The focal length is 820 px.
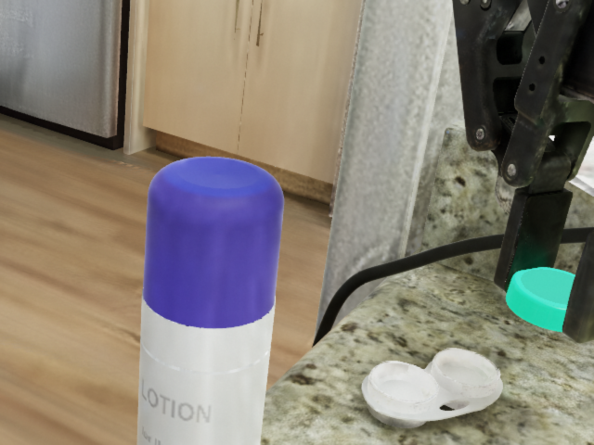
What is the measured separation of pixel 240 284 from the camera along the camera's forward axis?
207 millimetres

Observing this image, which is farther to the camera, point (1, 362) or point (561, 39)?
point (1, 362)

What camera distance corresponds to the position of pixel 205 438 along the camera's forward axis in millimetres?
224

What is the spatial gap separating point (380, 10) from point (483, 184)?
108 millimetres

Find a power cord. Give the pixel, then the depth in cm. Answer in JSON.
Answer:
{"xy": [497, 242], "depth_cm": 37.3}

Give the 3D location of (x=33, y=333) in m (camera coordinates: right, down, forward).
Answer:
(-0.599, 0.253, 1.876)

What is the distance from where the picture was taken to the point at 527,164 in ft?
0.880

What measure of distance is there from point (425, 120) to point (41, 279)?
181.4 cm

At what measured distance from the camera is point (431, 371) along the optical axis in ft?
1.129

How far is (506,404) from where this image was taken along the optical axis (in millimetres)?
344

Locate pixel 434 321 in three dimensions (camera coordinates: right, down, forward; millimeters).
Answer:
(67, 48, 402)

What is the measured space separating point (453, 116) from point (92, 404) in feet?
4.525

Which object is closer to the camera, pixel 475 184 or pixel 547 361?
pixel 547 361

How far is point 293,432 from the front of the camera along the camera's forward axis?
1.018ft

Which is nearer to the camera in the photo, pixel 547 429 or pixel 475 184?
pixel 547 429

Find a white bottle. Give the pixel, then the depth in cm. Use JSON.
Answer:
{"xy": [181, 394], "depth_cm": 21.8}

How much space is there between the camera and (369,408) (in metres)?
0.325

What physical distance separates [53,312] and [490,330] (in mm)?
1712

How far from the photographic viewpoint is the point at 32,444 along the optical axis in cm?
153.9
